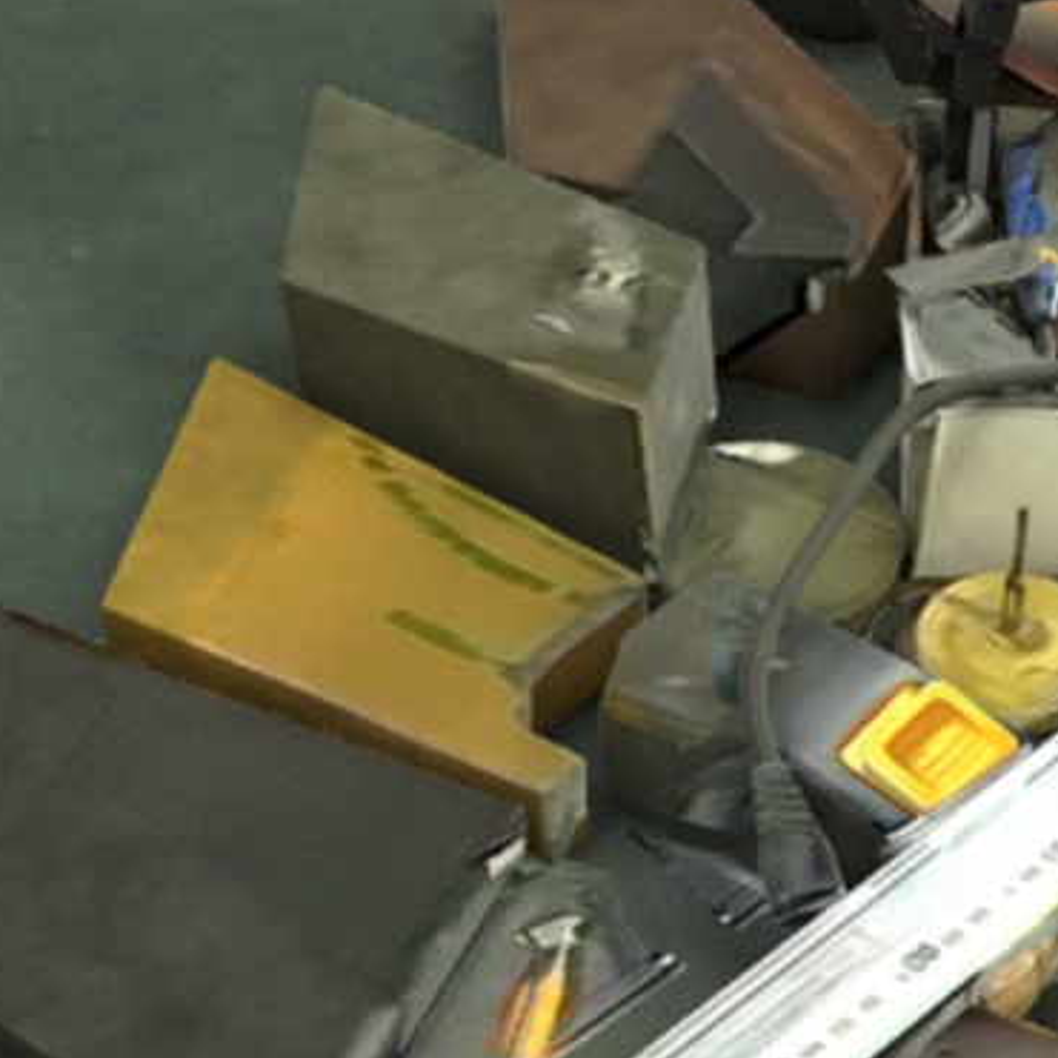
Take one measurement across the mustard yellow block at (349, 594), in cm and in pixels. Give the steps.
Real size ~ 13.0 cm
Edges: (149, 494), (574, 707)
Apparent size = sqrt((574 - 149)**2 + (707 - 494)**2) = 475 px
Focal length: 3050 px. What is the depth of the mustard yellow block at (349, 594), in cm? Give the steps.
Distance = focal length * real size / apparent size = 3050 * 13.0 / 475 = 83.5 cm
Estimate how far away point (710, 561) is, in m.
0.831
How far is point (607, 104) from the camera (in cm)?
92.1
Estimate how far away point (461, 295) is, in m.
0.829
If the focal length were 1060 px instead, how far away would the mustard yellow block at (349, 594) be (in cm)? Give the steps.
Distance = focal length * real size / apparent size = 1060 * 13.0 / 475 = 29.0 cm
